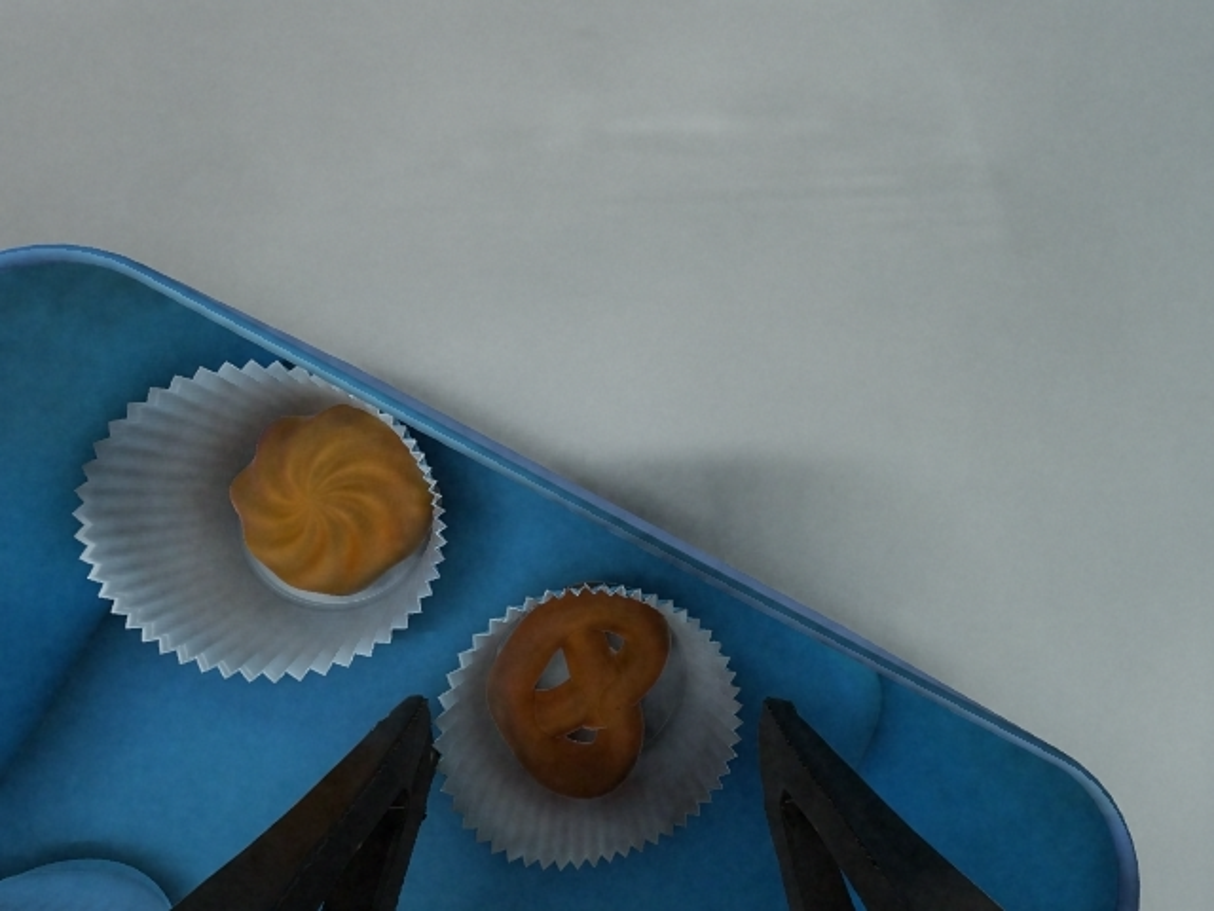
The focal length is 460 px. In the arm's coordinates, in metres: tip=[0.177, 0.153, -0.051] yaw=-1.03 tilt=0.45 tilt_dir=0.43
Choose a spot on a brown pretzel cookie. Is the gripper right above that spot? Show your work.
Brown pretzel cookie: at (556, 712)
Going straight down, the gripper lands at: (593, 689)
Gap right in the picture ≈ -0.008 m
Gap up in the picture ≈ -0.006 m
Picture right, in the arm's axes = (cos(yaw), sin(yaw)) = (cos(-1.03), sin(-1.03)) = (0.515, -0.857)
Picture up, in the arm's axes = (-sin(yaw), cos(yaw)) = (0.857, 0.515)
Move = gap right × picture right + gap up × picture up = -0.008 × (0.515, -0.857) + (-0.006) × (0.857, 0.515) = (-0.009, 0.004) m
New position = tip + move = (0.177, 0.153) + (-0.009, 0.004) = (0.168, 0.157) m
Length of the move = √((-0.009)² + 0.004²) = 0.010 m
Lined up (within 0.02 m)? 0.010 < 0.02, so yes
